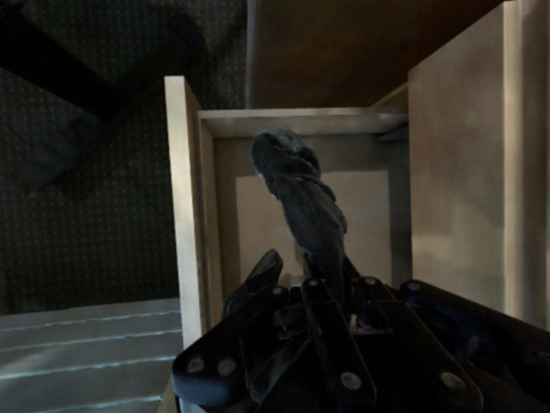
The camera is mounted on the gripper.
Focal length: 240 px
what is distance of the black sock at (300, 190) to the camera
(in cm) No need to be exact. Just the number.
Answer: 15
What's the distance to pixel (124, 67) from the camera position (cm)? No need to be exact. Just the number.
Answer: 69
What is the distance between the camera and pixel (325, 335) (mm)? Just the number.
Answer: 81
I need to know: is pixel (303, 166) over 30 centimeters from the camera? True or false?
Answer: false
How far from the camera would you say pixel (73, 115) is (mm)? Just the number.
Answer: 678
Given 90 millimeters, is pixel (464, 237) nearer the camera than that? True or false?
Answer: false
